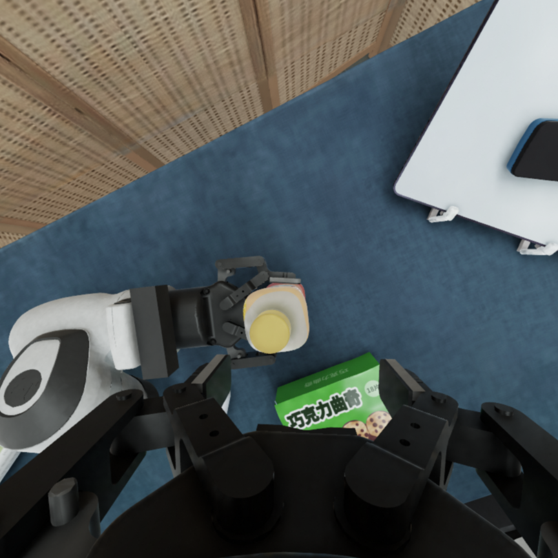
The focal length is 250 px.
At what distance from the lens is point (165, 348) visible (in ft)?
0.820

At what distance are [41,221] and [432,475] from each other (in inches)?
52.02

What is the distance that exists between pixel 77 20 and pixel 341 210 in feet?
2.025

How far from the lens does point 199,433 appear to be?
6.6 centimetres

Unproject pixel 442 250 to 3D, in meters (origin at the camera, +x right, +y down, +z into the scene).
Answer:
(0.254, -0.042, 0.390)

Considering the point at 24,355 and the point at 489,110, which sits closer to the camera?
the point at 24,355

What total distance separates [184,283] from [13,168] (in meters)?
0.716

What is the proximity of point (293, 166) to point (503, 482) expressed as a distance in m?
0.407

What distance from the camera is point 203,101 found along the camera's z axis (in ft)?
2.703

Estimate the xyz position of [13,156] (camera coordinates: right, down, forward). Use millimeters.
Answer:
(-693, -317, 698)

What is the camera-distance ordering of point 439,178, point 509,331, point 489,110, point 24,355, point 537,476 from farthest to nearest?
point 509,331 > point 439,178 > point 489,110 > point 24,355 > point 537,476

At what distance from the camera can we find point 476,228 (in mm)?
385

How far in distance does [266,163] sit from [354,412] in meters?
0.396

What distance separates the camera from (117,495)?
7.9 cm

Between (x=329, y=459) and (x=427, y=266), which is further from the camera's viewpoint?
(x=427, y=266)

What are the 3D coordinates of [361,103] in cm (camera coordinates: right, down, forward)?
(12.5, -26.4, 39.2)

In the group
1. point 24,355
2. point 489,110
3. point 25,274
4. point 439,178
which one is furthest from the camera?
point 25,274

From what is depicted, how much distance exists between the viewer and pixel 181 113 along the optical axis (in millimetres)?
830

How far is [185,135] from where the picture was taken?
933 mm

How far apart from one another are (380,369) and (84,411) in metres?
0.276

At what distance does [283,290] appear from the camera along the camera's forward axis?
9.08 inches

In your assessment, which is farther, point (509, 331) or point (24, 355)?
point (509, 331)

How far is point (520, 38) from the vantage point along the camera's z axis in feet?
0.784
